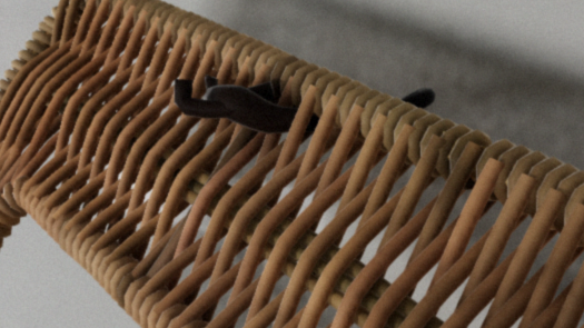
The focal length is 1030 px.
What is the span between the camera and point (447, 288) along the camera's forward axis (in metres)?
0.133

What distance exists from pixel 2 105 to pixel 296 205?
10.5 centimetres

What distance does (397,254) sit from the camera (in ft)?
0.468

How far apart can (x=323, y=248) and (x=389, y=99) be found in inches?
1.01

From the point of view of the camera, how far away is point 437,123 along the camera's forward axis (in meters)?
0.147

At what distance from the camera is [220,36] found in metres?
0.193

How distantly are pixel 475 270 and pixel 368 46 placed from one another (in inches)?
3.71

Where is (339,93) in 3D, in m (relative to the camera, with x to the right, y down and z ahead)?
(0.008, -0.011, 0.163)

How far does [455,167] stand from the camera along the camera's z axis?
140mm

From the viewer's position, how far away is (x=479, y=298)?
13.0 cm

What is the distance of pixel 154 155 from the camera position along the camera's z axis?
0.189m

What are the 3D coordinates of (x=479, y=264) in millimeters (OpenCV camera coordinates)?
(24, 13, 133)

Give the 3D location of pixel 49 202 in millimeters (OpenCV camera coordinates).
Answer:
(-48, 8, 203)

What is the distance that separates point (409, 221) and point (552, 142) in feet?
0.148

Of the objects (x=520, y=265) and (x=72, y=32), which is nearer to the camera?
(x=520, y=265)

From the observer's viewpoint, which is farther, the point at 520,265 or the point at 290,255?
the point at 290,255

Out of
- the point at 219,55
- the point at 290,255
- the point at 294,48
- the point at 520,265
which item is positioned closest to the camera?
the point at 520,265

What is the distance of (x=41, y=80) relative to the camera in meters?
0.231

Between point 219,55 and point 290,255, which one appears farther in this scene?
point 219,55

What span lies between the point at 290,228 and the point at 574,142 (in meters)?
0.053

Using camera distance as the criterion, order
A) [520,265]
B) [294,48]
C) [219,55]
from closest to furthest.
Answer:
1. [520,265]
2. [219,55]
3. [294,48]

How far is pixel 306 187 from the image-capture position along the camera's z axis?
16.2 centimetres
